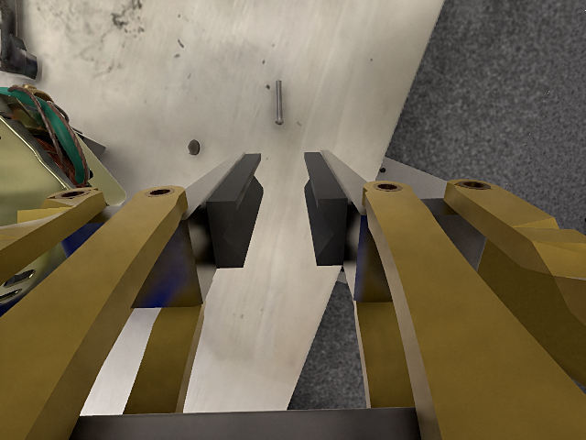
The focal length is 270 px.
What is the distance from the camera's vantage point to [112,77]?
0.174m

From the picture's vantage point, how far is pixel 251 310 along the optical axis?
0.192 m

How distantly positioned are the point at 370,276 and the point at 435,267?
31 millimetres

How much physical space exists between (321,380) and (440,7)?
3.606 ft

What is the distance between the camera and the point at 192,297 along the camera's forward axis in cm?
6.2

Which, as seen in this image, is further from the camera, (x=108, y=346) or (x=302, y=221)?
(x=302, y=221)

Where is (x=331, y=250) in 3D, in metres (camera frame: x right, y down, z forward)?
(0.011, 0.008, 0.074)

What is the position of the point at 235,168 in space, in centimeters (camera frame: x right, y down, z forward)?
(-2.2, -1.9, 10.1)

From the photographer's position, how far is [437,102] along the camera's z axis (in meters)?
0.896

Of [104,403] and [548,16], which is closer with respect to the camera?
[104,403]

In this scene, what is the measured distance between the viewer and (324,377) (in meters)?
0.992

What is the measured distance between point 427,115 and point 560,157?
1.605 ft

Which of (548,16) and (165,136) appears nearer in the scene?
(165,136)

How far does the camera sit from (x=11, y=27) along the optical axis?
0.536 feet

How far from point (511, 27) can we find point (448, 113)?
13.08 inches

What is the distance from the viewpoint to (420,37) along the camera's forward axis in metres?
0.174

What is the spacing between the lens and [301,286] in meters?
0.191
